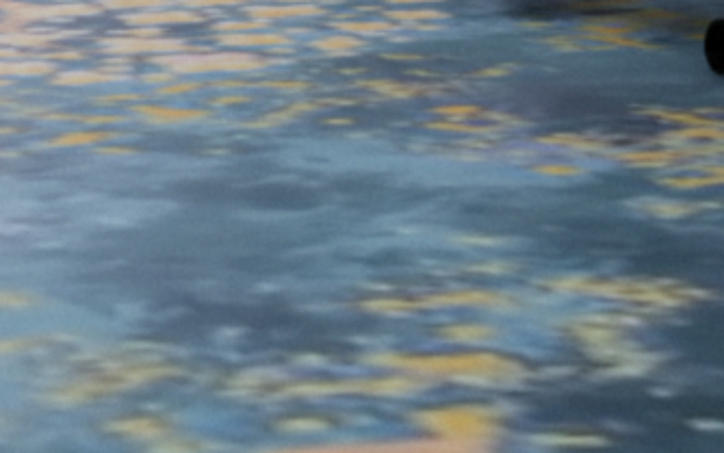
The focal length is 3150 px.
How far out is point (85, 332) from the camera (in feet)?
1.453

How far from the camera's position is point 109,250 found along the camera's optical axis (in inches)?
19.61

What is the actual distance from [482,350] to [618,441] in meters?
0.050

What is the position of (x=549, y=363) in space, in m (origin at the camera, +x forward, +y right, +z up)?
(0.424, 0.025, -0.018)

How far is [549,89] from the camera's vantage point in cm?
64.9

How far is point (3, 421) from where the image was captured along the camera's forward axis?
1.298 feet

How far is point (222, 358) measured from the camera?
1.402 ft

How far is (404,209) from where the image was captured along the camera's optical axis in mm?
529

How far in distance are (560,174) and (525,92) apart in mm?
90

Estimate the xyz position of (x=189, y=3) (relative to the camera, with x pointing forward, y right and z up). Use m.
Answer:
(0.788, -0.043, 0.056)

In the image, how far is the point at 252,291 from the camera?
0.468m

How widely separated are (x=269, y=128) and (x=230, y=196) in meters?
0.068

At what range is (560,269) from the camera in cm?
48.1

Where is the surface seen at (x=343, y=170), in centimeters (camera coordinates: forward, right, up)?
(56.5, -0.3, 1.0)

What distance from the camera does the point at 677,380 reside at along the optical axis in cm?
41.4
